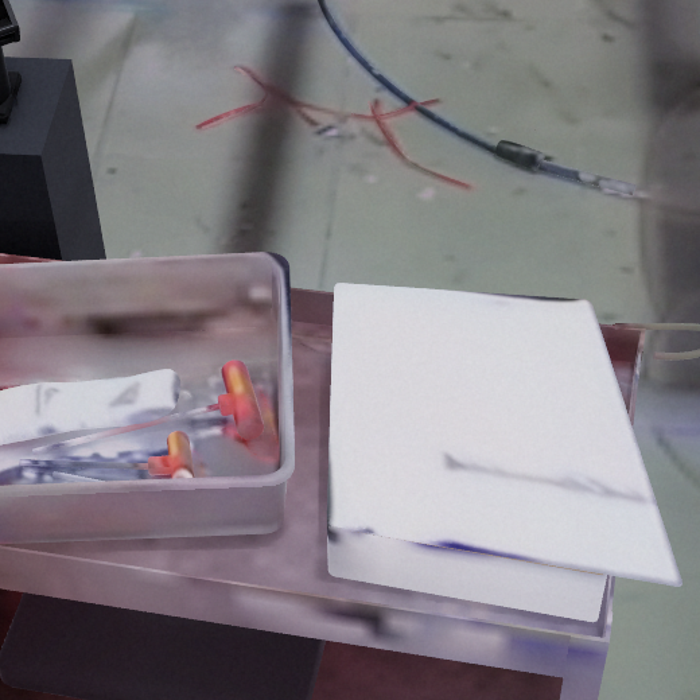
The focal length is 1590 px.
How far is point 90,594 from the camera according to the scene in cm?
127.9

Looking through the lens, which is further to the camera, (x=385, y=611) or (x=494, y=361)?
(x=494, y=361)

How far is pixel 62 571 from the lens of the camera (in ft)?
4.145

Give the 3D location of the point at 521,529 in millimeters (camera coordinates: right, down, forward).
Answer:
(133, 139, 1229)

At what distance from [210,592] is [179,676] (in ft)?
0.859

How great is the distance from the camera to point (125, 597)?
1.272 m

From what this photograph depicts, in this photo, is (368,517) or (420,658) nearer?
(368,517)

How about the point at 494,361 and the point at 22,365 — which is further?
the point at 22,365

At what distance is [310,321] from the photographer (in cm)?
148.8

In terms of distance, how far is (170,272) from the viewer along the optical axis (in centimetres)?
143.8

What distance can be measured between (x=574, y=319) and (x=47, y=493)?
473mm

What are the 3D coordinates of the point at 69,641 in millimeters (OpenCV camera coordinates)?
(-271, 281, 1503)

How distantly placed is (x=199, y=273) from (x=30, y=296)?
157 millimetres

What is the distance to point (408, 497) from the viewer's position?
125.2 cm

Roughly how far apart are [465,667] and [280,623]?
335 millimetres

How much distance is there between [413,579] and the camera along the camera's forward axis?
1.259m

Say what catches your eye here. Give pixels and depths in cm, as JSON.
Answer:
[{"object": "blue hose", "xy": [532, 163], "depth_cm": 263.3}]

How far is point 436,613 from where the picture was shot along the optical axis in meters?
1.208
